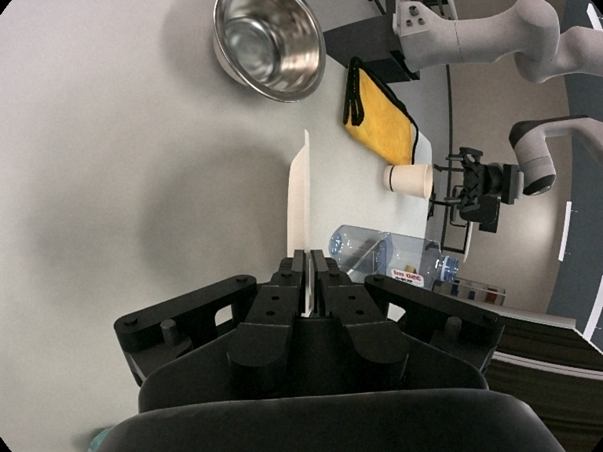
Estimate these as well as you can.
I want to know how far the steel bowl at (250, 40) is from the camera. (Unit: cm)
20.7 centimeters
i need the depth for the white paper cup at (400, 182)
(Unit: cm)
45.6 centimeters
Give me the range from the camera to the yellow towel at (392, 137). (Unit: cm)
45.8 centimeters
